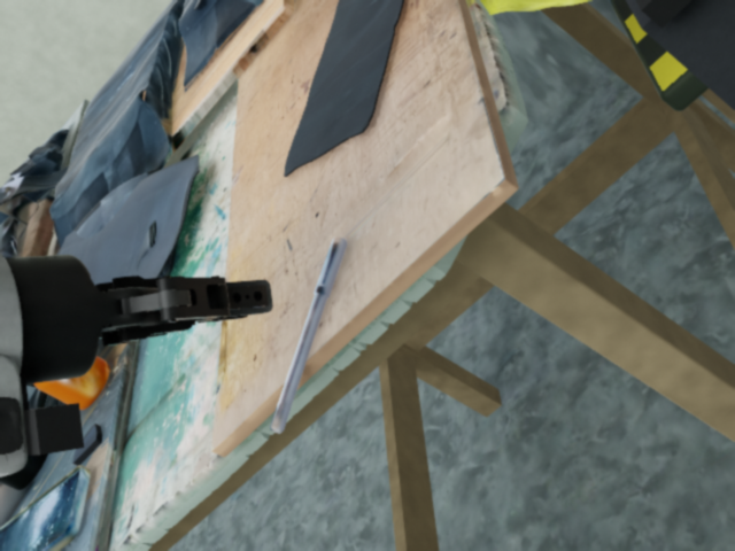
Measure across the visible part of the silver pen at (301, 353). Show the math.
Real span ~ 15.0 cm
Edge pixels: (274, 432), (341, 237)
Apparent span = sqrt((341 - 274)**2 + (432 - 237)**2) = 206 px
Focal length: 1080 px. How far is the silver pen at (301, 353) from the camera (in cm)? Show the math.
Distance from the camera = focal length * real span / apparent span = 1080 * 15.0 / 206 = 78.6 cm
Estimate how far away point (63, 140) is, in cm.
167.3
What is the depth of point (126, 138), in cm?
130.6
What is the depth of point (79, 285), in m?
0.624
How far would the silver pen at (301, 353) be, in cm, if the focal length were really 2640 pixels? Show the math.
Distance from the camera = focal length * real span / apparent span = 2640 * 15.0 / 206 = 192.2 cm
